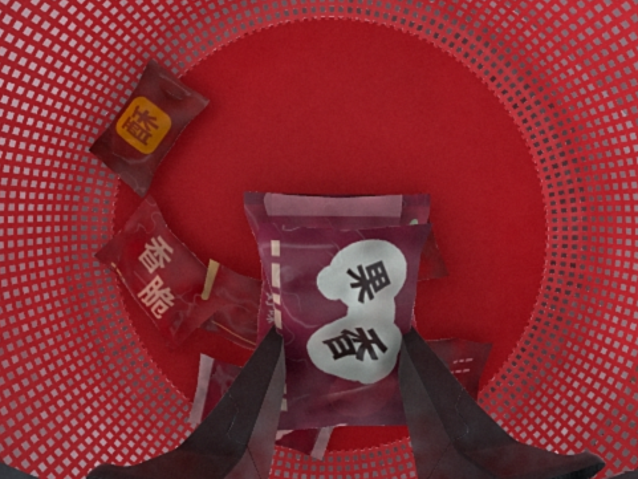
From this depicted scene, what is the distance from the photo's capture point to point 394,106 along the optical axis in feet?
0.56

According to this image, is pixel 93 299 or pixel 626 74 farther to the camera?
pixel 93 299

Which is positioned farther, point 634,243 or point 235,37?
point 235,37

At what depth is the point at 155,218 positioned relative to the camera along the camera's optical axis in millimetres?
165

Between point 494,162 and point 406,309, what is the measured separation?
0.10 meters

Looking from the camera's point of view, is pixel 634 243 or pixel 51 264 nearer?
pixel 634 243

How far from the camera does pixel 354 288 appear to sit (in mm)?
110

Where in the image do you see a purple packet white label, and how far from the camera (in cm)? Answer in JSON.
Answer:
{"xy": [329, 361], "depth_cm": 11.8}

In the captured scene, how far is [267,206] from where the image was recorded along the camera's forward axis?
0.467ft

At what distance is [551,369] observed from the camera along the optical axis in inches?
6.46

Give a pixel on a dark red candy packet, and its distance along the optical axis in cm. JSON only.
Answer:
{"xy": [139, 118], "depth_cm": 15.6}

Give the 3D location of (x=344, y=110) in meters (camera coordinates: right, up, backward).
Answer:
(0.012, 0.061, -0.170)

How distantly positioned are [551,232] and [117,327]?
0.24m

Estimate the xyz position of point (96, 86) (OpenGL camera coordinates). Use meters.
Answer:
(-0.107, 0.074, -0.146)

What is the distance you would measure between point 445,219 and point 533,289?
0.213 ft

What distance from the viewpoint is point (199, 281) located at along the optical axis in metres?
0.17

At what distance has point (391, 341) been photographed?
0.12 meters

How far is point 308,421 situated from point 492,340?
0.11 metres

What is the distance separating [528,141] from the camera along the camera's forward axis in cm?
16.9
